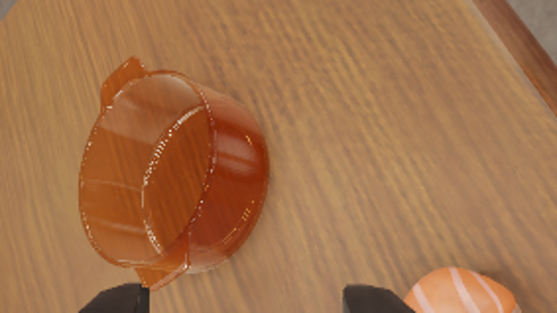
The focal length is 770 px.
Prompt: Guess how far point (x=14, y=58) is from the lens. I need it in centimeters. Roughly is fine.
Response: 48 cm

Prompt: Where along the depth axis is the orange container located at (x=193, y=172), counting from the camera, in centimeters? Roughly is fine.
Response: 35 cm

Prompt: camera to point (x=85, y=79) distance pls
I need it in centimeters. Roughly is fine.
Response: 43 cm

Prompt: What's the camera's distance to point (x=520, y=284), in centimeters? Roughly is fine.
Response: 25 cm

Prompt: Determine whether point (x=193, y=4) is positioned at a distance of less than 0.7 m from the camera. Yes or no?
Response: yes

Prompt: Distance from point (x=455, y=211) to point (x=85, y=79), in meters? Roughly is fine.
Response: 0.24 m

